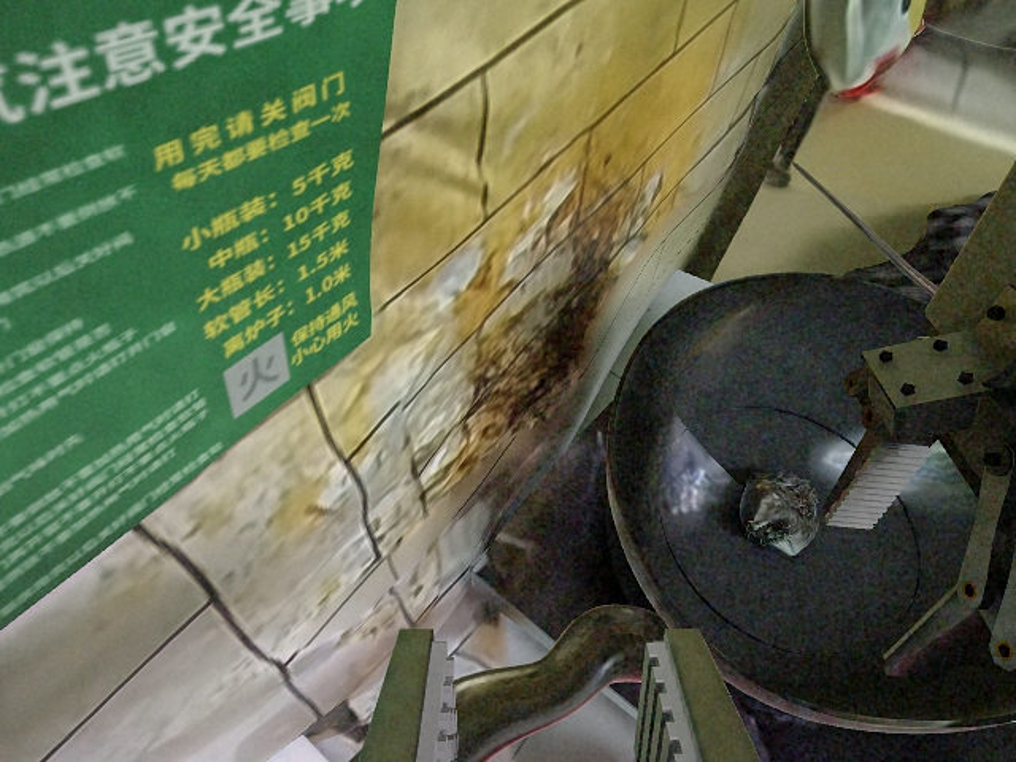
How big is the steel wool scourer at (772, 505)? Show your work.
Actual span ~ 5.6 cm
Endpoints: (743, 493), (819, 526)
Span in pixels = sqrt((819 - 743)**2 + (526 - 493)**2) = 83 px
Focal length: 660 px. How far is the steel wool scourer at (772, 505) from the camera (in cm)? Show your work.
Distance from the camera = focal length * actual span / span in pixels = 660 * 5.6 / 83 = 44.5 cm
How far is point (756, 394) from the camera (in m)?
0.51
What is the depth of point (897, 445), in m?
0.27
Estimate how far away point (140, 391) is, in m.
0.17
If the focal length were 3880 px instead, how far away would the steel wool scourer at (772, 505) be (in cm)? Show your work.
Distance from the camera = focal length * actual span / span in pixels = 3880 * 5.6 / 83 = 261.8 cm
